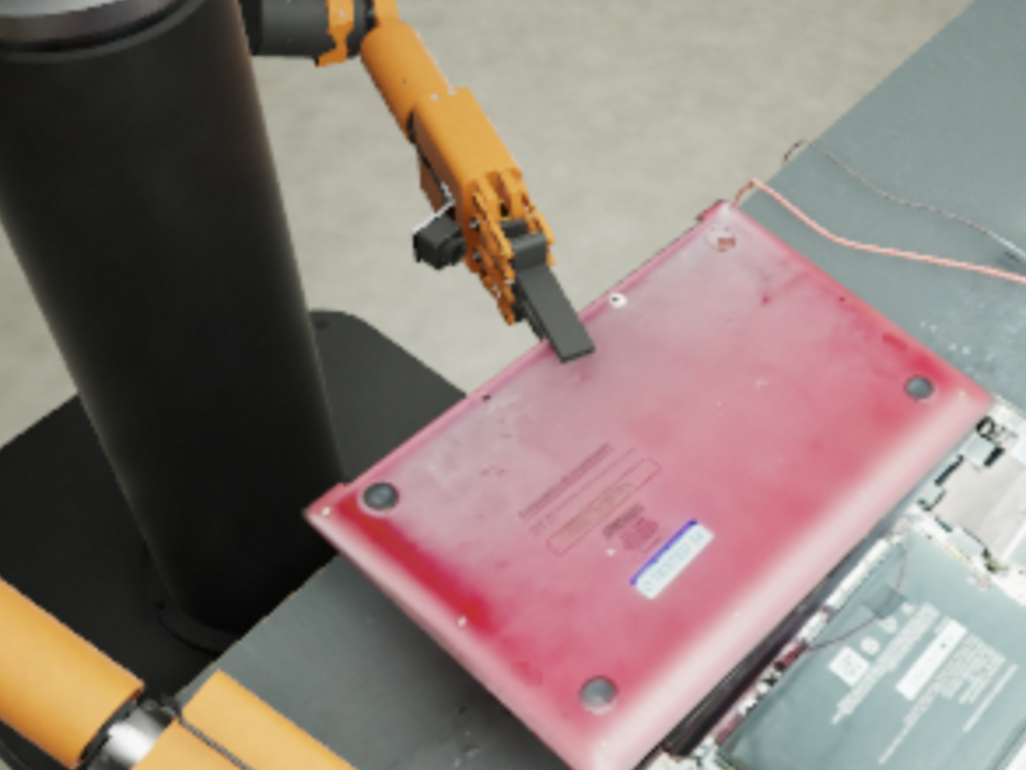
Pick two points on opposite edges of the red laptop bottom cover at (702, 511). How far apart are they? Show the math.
Real size ≈ 21.7 cm
Endpoints: (536, 345), (796, 605)
Apparent size = √((796 - 536)² + (605 - 345)²) = 368 px
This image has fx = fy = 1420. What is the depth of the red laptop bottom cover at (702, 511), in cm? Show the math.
Distance = focal length × real size / apparent size = 1420 × 21.7 / 368 = 83.7 cm
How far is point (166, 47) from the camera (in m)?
0.698
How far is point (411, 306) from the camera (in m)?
1.876
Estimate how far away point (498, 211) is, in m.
0.858
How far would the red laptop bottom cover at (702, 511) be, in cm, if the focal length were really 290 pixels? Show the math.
Distance = focal length × real size / apparent size = 290 × 21.7 / 368 = 17.1 cm
